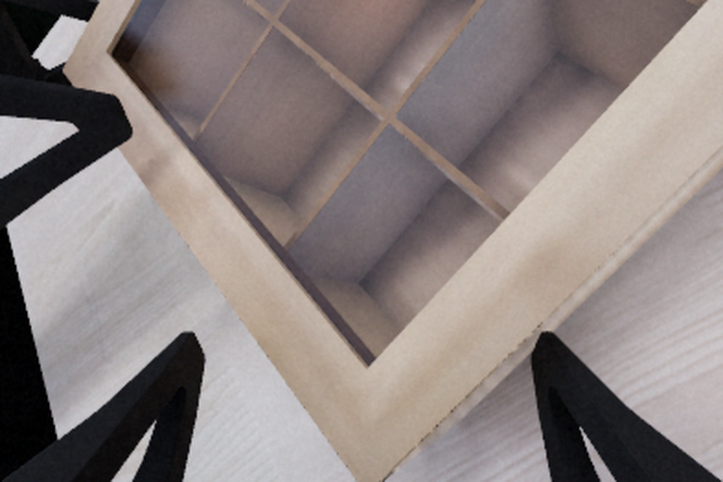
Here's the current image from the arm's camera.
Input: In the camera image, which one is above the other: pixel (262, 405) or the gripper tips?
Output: In the camera image, the gripper tips are above pixel (262, 405).
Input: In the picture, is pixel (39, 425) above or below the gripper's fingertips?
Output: Pixel (39, 425) appears below the gripper's fingertips in the picture.
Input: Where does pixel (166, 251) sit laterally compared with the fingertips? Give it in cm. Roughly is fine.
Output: It's 14 centimetres left.
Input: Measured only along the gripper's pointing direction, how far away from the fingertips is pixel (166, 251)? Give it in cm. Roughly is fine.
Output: About 14 centimetres, forward only.
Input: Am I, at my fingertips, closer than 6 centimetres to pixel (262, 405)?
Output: no
